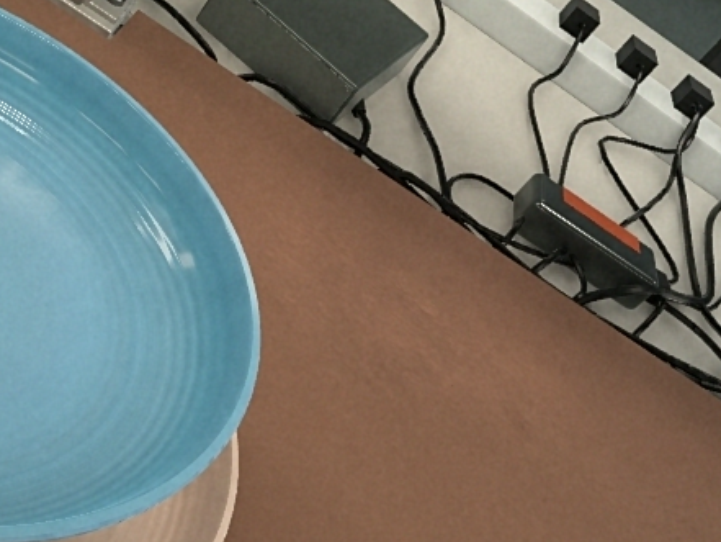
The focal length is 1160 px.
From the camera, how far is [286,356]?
0.491m

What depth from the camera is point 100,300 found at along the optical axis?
1.107 feet

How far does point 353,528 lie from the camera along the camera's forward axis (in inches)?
17.56

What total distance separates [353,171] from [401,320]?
0.354 ft

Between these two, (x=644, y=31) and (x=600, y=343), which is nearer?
(x=600, y=343)

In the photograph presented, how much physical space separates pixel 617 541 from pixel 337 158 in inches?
9.47

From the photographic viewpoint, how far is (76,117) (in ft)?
1.223

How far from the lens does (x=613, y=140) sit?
910 millimetres

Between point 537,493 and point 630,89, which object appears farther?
point 630,89

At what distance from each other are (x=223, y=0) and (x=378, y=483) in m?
0.304

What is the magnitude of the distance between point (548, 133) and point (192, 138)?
0.377 metres

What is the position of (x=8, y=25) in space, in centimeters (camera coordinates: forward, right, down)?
(36.4, -11.3, -7.9)

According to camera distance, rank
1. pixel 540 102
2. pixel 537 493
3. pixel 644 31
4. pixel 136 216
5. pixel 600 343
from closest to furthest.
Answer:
pixel 136 216 < pixel 537 493 < pixel 600 343 < pixel 540 102 < pixel 644 31

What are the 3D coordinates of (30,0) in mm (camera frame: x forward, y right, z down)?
(556, -162, -132)

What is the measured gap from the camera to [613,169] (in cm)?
87.4

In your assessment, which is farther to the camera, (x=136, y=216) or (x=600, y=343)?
(x=600, y=343)

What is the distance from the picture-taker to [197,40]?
624 millimetres

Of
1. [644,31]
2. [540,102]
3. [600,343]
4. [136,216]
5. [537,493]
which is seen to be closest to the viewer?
[136,216]

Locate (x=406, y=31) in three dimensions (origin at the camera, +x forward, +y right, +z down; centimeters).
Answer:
(73.5, 2.9, -15.2)

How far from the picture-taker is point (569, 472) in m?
0.559

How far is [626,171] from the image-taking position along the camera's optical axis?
0.904 m

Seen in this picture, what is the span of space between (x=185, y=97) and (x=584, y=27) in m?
0.444

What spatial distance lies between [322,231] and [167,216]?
212mm
